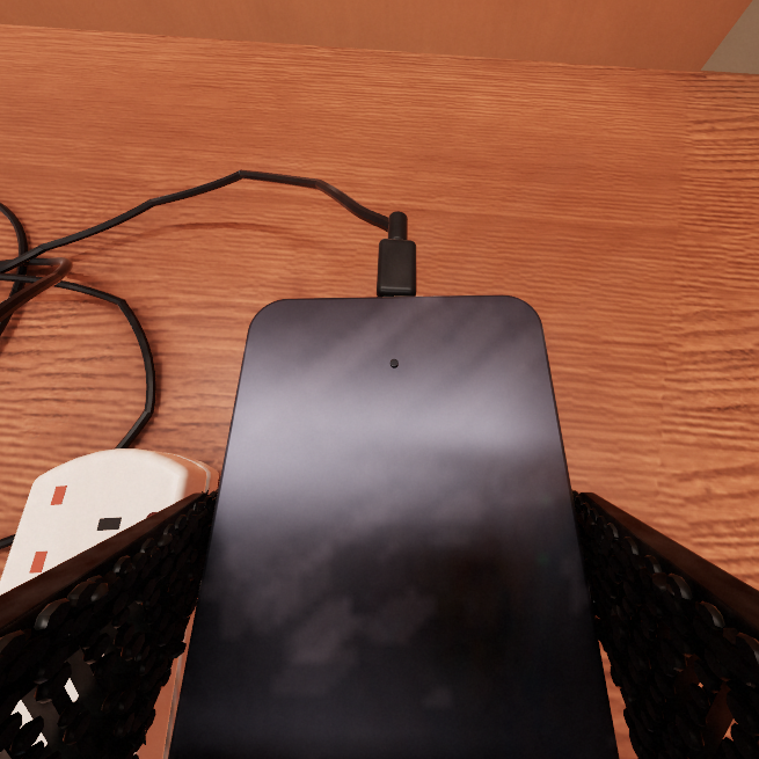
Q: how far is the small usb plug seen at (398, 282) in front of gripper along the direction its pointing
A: 4 cm
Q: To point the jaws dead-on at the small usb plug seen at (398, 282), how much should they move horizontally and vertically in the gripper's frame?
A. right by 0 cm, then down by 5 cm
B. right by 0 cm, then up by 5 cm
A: B
